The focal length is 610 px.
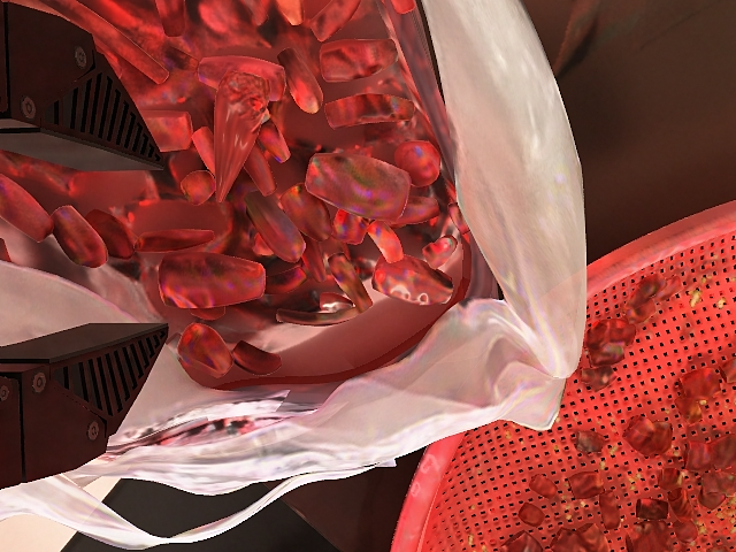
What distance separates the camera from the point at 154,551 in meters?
0.839

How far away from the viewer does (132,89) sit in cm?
25.7

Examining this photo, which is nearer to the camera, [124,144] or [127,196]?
[124,144]

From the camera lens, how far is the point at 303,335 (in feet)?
0.906

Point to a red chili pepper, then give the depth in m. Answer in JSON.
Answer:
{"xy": [231, 115], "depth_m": 0.243}

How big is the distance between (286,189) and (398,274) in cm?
6.2

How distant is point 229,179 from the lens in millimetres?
247

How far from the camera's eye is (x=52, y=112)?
0.142 metres

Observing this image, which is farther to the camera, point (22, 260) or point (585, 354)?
point (585, 354)

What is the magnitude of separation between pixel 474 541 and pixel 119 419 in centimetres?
27.3

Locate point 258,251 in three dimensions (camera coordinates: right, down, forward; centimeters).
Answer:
(-4.8, -1.1, 26.6)

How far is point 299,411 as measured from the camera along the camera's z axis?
0.264 metres

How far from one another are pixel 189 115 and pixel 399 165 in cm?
9.1

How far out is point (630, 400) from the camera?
36.0 centimetres

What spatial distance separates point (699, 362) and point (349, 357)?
217mm

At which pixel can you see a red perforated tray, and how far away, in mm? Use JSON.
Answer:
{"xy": [435, 468], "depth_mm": 310}

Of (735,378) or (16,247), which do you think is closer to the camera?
(16,247)

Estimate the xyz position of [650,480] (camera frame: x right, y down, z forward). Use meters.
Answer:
(0.166, 0.120, 0.359)

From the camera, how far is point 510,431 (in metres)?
0.368
